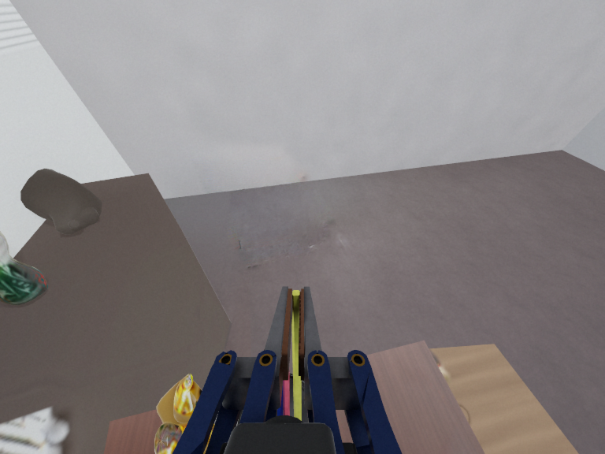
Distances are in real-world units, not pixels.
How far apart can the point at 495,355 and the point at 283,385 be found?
66.6 cm

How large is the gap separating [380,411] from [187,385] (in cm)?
17.8

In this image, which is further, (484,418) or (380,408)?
(484,418)

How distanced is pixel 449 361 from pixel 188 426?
0.712m

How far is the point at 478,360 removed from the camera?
55.9 cm

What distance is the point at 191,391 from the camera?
20.8 cm

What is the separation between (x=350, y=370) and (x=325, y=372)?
1.1cm

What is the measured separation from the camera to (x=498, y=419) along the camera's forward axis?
0.481 m

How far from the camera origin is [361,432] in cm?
9.3

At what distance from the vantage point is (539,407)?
0.494 meters

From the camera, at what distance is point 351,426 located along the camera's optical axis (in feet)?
0.309

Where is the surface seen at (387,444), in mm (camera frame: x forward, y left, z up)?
(67, -28, -71)

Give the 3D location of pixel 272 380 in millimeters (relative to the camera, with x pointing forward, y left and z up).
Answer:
(86, 13, -64)

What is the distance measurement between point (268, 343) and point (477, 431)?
0.678 meters

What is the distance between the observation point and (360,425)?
0.310 ft

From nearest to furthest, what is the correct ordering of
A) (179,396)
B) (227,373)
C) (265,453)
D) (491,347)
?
1. (265,453)
2. (227,373)
3. (179,396)
4. (491,347)

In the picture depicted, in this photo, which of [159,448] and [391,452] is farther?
[159,448]

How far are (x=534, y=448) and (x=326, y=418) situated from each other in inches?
29.51

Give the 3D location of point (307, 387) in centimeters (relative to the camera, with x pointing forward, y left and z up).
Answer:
(9.4, -0.2, -7.3)

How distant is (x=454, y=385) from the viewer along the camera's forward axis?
0.521m

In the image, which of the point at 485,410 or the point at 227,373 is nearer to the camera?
the point at 227,373

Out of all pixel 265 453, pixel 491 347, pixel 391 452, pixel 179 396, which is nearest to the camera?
pixel 265 453

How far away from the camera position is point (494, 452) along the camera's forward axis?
1.463ft
